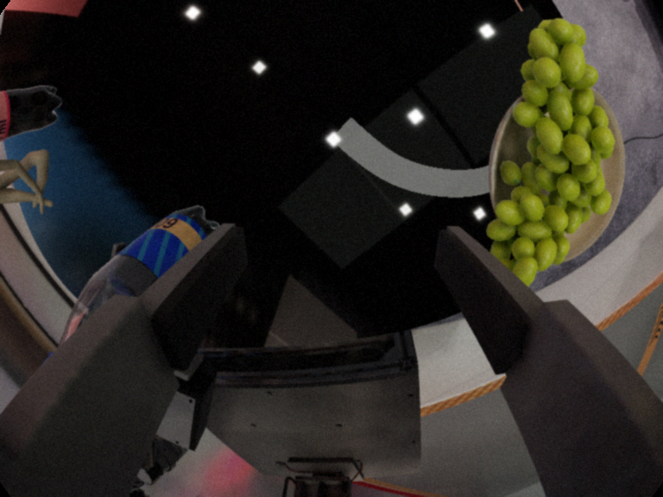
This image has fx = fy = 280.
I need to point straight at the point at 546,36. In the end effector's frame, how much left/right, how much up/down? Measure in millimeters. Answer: Move the gripper 139 millimeters right and 118 millimeters up.
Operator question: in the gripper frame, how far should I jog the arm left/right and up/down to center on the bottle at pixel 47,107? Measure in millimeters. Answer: Shift 374 millimeters left and 120 millimeters up.
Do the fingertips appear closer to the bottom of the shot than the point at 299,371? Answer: No.
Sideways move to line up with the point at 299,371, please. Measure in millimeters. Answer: Approximately 64 millimeters left.
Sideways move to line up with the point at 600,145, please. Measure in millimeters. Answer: Approximately 184 millimeters right.
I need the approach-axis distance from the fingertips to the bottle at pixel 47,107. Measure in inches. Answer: Close to 6.6 inches.
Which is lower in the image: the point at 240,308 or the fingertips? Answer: The point at 240,308 is lower in the image.
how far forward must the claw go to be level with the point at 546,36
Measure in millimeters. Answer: 87 millimeters forward.
